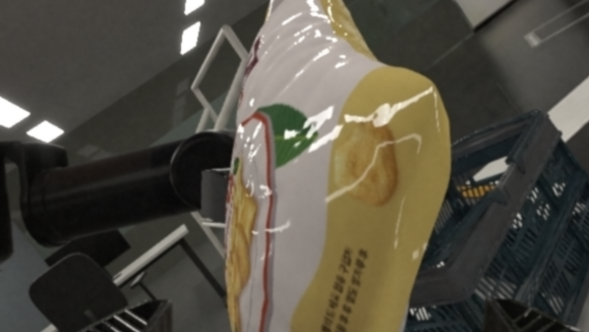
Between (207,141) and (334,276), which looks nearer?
(334,276)

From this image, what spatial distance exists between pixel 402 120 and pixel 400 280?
0.117 feet

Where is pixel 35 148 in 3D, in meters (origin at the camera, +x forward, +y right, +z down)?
(0.566, -0.268, -0.019)

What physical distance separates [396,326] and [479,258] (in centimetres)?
38.2

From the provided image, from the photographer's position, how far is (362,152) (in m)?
0.127

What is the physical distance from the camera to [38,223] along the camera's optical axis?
54.0cm

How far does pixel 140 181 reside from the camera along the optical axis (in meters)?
0.524

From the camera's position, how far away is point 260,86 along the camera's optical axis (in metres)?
0.197

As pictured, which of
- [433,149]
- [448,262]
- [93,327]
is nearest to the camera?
[433,149]

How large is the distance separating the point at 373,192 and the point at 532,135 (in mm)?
531

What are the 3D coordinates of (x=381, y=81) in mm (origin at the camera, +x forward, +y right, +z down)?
(127, 21, -20)

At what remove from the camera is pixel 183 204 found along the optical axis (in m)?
0.528

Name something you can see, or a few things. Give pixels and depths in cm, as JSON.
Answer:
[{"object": "yellow snack bag", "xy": [342, 306], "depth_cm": 14.2}, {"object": "white wire rack", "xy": [231, 35], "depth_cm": 130.0}]

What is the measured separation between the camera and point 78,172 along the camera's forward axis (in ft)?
1.784

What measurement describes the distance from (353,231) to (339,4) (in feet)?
0.464

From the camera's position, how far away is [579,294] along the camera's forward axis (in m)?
0.541

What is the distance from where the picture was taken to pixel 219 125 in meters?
1.271

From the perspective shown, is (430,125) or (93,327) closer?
(430,125)
